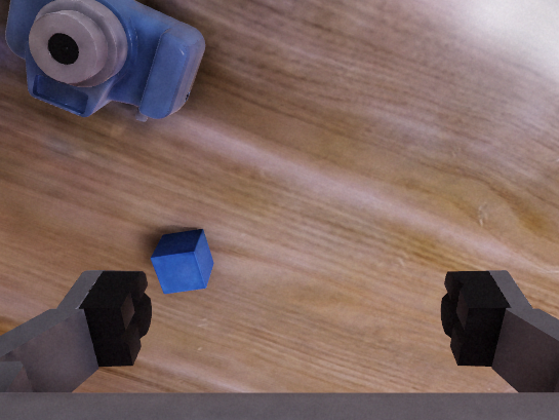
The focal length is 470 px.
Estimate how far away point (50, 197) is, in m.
0.275
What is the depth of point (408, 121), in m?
0.254
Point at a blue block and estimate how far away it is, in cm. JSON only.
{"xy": [178, 266], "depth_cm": 26.5}
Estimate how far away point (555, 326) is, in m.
0.100
